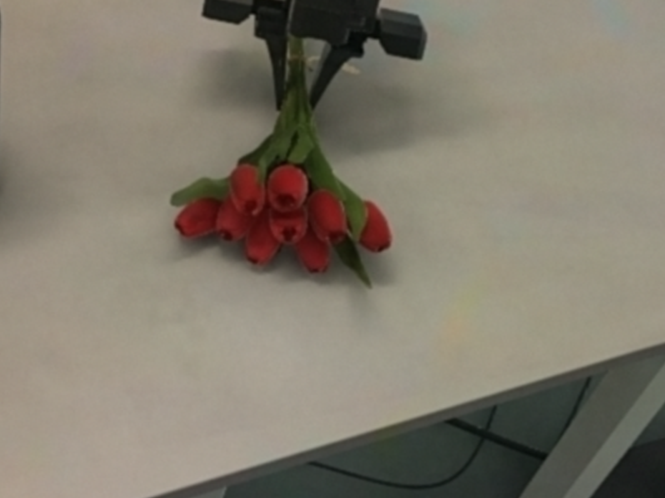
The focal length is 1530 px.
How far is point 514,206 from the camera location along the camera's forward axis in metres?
1.32

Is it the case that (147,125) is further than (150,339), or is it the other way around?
(147,125)

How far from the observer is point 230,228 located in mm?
1209

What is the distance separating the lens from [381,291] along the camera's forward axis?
1.25 m

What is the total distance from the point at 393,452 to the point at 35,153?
897 millimetres

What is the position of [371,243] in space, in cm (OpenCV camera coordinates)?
(3.1, -0.5, 121.7)

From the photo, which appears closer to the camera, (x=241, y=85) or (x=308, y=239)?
(x=308, y=239)

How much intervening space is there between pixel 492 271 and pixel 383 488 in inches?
30.24

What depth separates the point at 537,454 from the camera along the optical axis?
80.51 inches

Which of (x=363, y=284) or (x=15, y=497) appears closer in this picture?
(x=15, y=497)

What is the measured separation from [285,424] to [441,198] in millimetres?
264

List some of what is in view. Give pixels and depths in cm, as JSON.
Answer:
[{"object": "red flowers", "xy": [293, 161], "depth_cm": 120.2}]

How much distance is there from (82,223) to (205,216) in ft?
0.33

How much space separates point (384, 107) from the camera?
53.34 inches

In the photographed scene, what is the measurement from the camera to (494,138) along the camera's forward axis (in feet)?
4.46

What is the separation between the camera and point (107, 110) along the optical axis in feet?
4.25

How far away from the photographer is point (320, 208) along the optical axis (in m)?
1.20

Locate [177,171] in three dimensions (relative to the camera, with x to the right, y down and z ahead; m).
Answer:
(-0.129, -0.064, 1.273)
